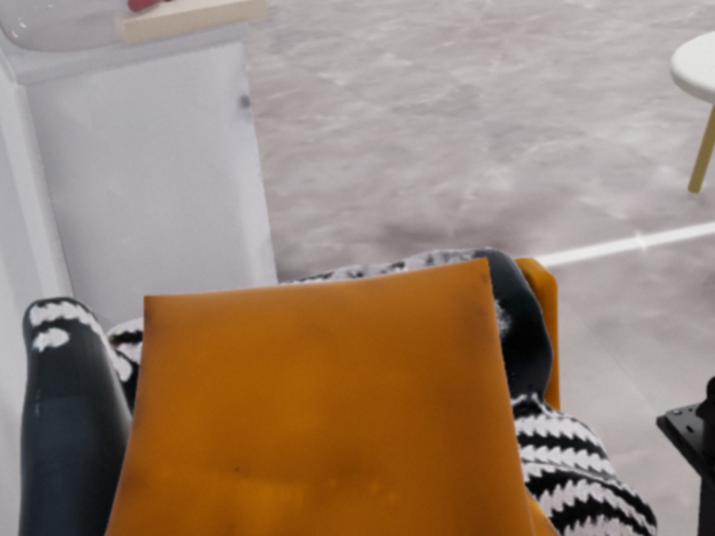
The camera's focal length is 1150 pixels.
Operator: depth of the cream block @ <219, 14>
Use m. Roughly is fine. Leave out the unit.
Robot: 1.77
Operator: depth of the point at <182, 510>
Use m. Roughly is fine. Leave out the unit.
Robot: 0.93
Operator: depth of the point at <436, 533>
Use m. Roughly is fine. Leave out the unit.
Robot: 0.91
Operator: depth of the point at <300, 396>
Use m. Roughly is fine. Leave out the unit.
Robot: 1.01
